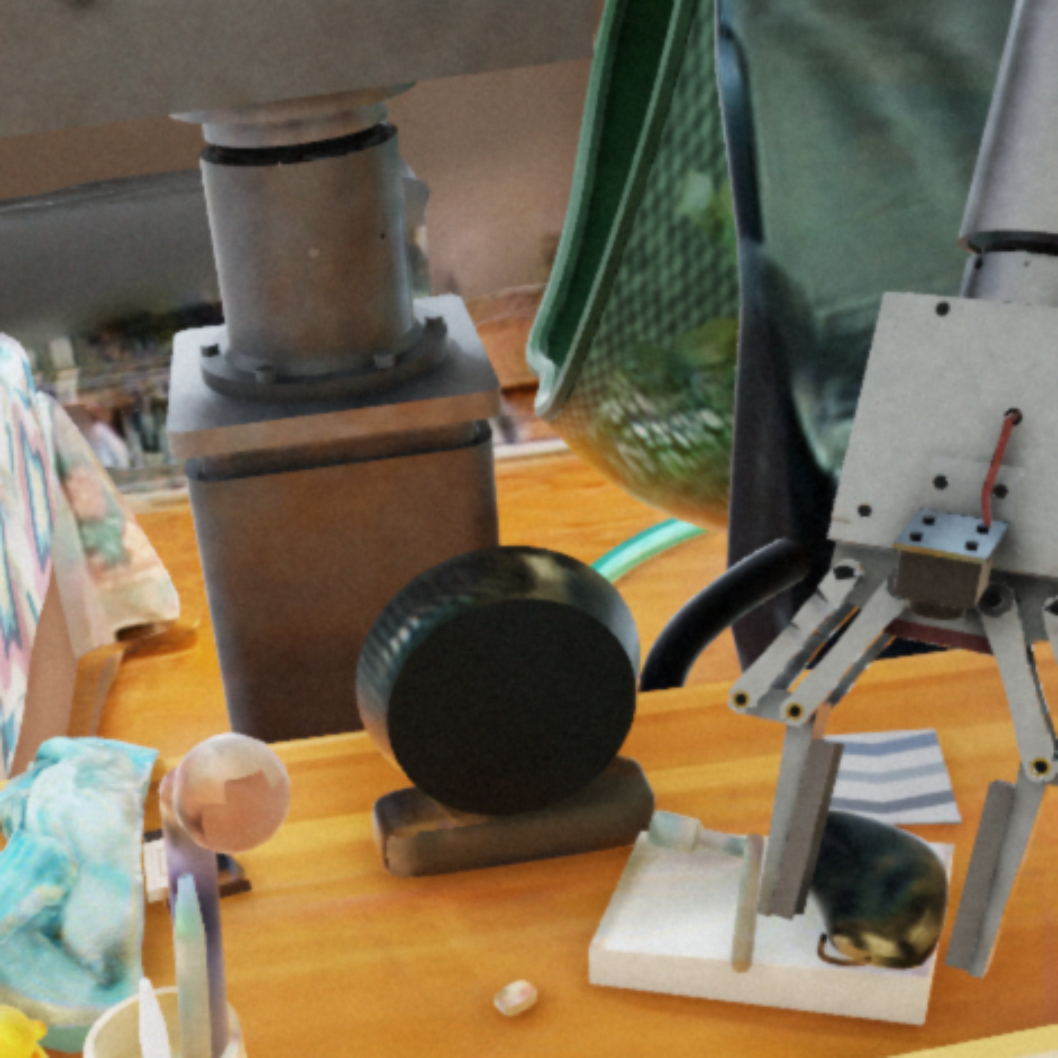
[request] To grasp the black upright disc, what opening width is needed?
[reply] approx. 4.1 inches
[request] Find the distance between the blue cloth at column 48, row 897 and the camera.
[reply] approx. 24.4 inches
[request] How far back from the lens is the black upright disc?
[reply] approx. 22.9 inches
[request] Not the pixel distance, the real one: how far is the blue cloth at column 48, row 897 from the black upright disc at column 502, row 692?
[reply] approx. 7.7 inches
